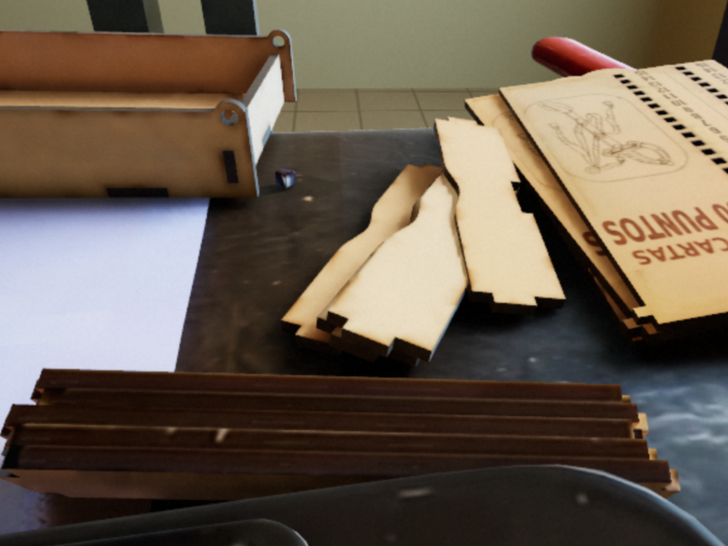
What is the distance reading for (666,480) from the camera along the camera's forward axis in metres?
0.076

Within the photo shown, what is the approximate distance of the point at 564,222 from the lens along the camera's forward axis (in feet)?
0.497

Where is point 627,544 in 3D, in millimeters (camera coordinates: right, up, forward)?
(30, -31, 66)

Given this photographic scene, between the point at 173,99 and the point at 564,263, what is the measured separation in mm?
168

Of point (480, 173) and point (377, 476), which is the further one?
point (480, 173)

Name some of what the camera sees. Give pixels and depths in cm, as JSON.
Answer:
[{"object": "upright strip", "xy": [243, 469], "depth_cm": 8.0}, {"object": "light brown wooden box", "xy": [160, 114], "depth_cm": 16.9}, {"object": "wooden panel", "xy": [608, 276], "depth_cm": 13.2}, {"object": "side strip", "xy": [483, 229], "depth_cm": 14.9}]

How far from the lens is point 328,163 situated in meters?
0.205

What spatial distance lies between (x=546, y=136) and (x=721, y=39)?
106.0 cm

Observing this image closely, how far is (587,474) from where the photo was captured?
0.075m

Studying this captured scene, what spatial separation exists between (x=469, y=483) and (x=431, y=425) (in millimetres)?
11

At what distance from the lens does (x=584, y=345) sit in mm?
124

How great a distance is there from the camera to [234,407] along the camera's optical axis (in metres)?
0.090

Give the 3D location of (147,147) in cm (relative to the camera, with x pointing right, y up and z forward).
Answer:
(-5.6, 3.3, 17.4)

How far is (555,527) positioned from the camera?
0.226ft

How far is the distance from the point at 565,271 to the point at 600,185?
2.9cm

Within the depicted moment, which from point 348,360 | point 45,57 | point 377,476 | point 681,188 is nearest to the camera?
point 377,476

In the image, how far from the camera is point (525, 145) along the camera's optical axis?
188 mm

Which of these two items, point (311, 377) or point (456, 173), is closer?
point (311, 377)
